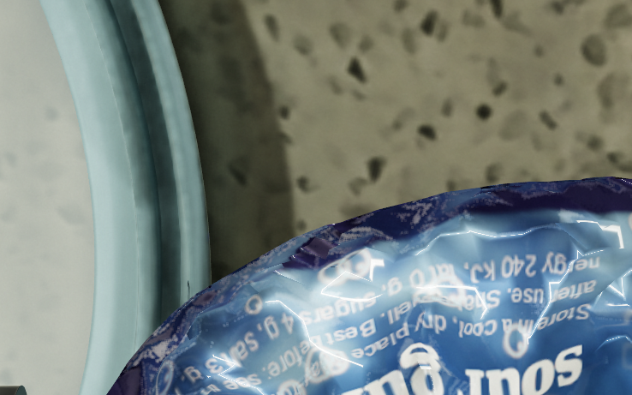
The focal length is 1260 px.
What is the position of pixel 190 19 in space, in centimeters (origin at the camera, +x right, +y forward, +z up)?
(-1.7, 16.8, 2.4)

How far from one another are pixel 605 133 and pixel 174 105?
2.27 inches

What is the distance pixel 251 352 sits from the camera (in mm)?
117

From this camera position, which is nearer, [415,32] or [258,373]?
[258,373]

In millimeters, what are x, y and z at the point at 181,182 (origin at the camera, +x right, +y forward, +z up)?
(-17, 157, 2)

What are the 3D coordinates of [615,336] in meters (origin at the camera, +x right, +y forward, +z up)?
(0.028, 0.120, -0.013)

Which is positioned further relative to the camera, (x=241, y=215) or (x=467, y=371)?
(x=241, y=215)

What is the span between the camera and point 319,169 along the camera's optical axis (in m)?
0.174

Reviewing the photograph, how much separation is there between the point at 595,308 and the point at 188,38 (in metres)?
0.075

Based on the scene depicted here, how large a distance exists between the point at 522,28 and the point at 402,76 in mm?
17

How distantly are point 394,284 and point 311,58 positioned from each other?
5.9cm

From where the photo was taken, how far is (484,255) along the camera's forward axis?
115mm

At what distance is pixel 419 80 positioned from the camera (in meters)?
0.168

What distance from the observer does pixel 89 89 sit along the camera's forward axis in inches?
6.53

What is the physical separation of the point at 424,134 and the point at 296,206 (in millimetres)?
21

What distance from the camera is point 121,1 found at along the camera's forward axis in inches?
6.23

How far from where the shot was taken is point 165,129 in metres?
0.163

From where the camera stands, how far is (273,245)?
0.587 ft

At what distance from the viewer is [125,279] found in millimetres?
173

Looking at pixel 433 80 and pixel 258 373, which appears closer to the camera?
pixel 258 373
